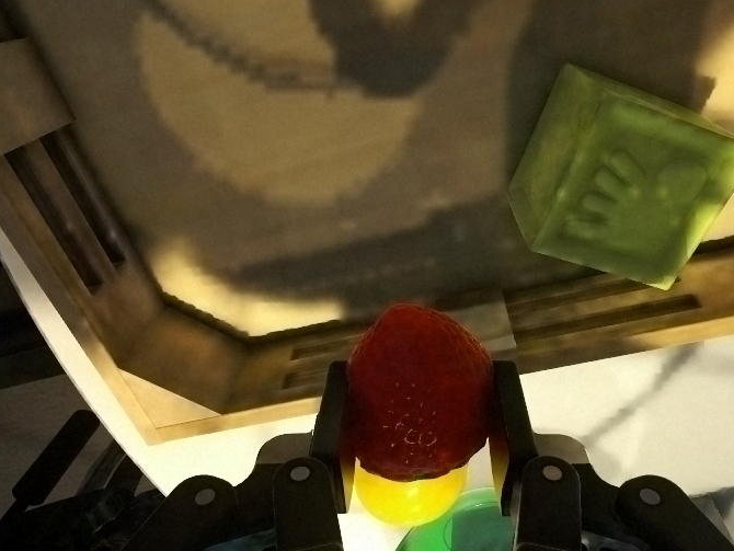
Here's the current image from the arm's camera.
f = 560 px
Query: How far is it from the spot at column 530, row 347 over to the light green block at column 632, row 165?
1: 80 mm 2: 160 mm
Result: 1: 80 mm
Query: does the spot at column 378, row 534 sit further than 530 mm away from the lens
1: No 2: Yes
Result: 1: No
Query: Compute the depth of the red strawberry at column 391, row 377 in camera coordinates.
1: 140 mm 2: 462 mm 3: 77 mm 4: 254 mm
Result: 1: 140 mm
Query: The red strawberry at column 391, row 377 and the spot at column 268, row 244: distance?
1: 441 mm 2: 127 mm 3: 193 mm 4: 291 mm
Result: 2: 127 mm
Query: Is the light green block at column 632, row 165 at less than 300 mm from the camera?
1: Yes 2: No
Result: 1: Yes
